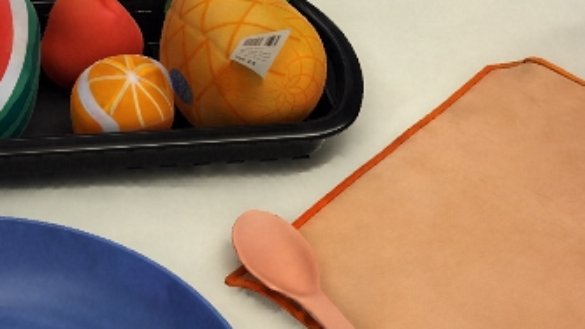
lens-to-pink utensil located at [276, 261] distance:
531 mm.
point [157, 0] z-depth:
670 mm.
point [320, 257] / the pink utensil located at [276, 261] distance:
25 mm.
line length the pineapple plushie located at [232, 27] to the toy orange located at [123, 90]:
63 mm.
